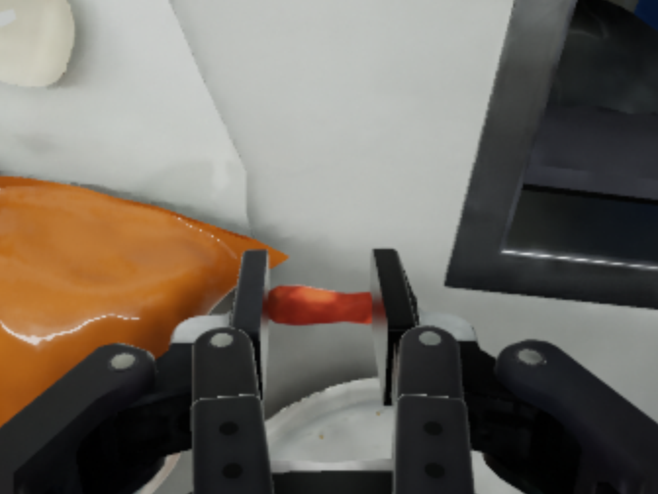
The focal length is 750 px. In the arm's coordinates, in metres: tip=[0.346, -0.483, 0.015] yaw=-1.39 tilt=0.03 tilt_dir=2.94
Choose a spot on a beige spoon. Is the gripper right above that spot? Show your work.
Beige spoon: pixel (14, 55)
Going straight down, the gripper lands at: (319, 175)
Gap right in the picture ≈ -0.093 m
Gap up in the picture ≈ 0.041 m
Picture right, in the arm's axes = (cos(yaw), sin(yaw)) = (cos(-1.39), sin(-1.39)) = (0.180, -0.984)
Picture up, in the arm's axes = (-sin(yaw), cos(yaw)) = (0.984, 0.180)
Move = gap right * picture right + gap up * picture up = -0.093 * (0.180, -0.984) + 0.041 * (0.984, 0.180) = (0.024, 0.099) m
Target = tip + move = (0.346, -0.483) + (0.024, 0.099) = (0.370, -0.384) m
Distance to move = sqrt(0.024^2 + 0.099^2) = 0.102 m
Lined up (within 0.02 m)? 0.102 >= 0.02, so no
